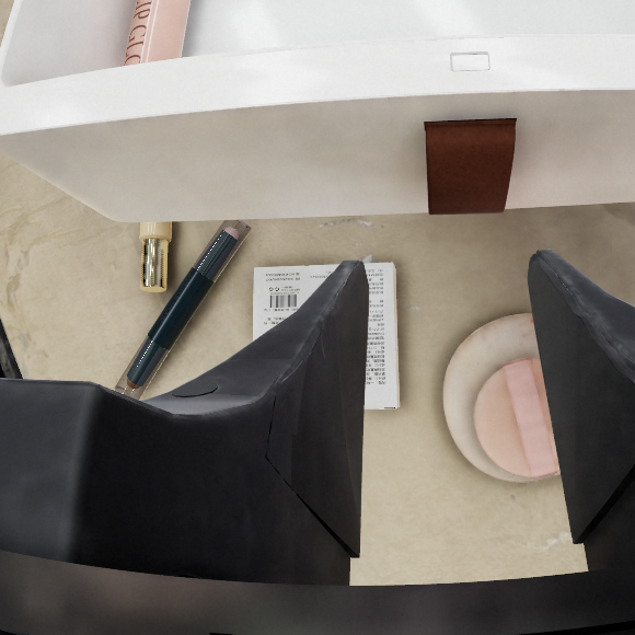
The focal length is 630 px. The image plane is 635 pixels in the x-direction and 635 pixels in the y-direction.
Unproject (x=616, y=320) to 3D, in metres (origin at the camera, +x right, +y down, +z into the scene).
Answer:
(0.046, 0.001, 0.090)

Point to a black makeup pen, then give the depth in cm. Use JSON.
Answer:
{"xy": [192, 300], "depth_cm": 35.2}

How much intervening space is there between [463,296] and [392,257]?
45 millimetres

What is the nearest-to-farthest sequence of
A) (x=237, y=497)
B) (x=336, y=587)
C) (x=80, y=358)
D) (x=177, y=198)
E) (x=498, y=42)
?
(x=336, y=587) < (x=237, y=497) < (x=498, y=42) < (x=177, y=198) < (x=80, y=358)

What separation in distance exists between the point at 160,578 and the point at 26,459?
13 millimetres

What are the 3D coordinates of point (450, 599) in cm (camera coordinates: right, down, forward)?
(0.6, 1.4, 2.8)

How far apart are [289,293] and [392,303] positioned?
0.183 feet

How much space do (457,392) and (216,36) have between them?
0.21m

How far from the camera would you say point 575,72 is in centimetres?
11.0

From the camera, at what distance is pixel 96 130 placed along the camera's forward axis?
13.5 centimetres

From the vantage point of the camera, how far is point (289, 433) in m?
0.09

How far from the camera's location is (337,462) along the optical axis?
4.42 inches

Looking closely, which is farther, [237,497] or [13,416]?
[237,497]

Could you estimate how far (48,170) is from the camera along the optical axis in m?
0.16

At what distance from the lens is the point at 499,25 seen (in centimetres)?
18.6

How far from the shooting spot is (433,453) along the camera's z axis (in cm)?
32.7

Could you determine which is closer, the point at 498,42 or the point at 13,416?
the point at 13,416

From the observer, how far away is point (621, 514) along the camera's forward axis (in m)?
0.09

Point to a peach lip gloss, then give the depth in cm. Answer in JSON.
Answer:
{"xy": [161, 4], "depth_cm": 19.2}
